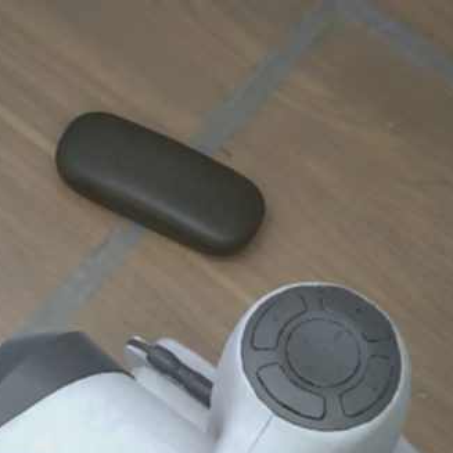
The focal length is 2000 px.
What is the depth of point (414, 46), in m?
1.546
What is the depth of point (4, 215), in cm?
150.1
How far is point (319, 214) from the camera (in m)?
1.500
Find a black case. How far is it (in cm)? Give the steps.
Pixel: (214, 198)
Opposite edges: (61, 135), (258, 231)
Apparent span = √((258 − 61)² + (231 − 135)²) = 219 px
Physical span ≈ 16.4 cm
Distance from the camera = focal length × physical span / apparent span = 2000 × 16.4 / 219 = 149.8 cm
